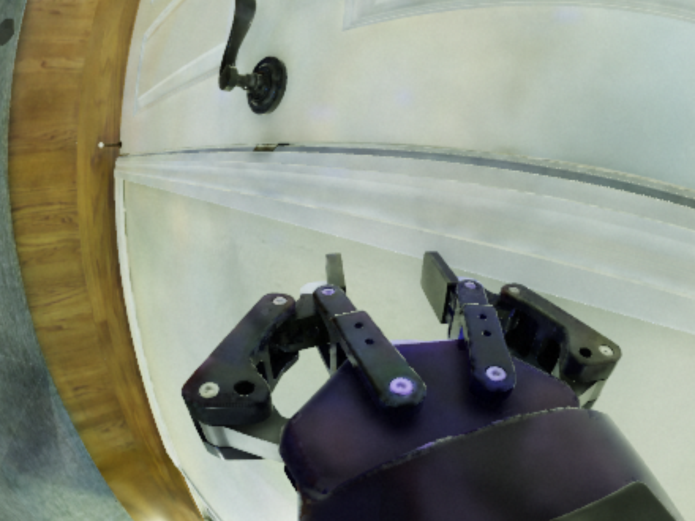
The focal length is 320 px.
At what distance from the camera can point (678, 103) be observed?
9.4 cm

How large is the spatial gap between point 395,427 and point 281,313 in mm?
57

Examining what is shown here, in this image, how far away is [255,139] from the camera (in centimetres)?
32.7

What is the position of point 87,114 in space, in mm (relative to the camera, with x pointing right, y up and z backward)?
(-846, 459, -737)

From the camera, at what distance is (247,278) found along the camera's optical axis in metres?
0.38

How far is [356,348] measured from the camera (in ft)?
0.28

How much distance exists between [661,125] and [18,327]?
1440 mm

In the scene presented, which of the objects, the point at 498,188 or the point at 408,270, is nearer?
the point at 498,188

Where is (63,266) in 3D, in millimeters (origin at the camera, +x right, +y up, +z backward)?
(-954, -34, -801)

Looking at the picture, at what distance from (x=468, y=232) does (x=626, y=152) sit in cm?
10.8

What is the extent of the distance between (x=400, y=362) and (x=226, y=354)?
0.05 m

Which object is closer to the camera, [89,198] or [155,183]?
[155,183]

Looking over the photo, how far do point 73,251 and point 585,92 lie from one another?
1265 mm

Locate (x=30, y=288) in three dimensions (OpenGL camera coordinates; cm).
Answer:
(-105.0, -11.1, -71.1)

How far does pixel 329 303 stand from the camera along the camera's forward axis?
0.375 ft

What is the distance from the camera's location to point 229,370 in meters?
0.08

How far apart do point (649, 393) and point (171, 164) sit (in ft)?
2.14

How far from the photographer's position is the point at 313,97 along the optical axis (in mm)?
262

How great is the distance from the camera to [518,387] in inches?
3.03

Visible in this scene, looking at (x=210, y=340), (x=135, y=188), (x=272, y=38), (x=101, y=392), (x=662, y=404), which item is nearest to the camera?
(x=662, y=404)

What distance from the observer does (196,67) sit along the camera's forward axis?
1.371 feet

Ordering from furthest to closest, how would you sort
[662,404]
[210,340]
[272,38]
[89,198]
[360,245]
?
[89,198], [210,340], [272,38], [360,245], [662,404]

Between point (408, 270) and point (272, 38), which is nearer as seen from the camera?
point (408, 270)
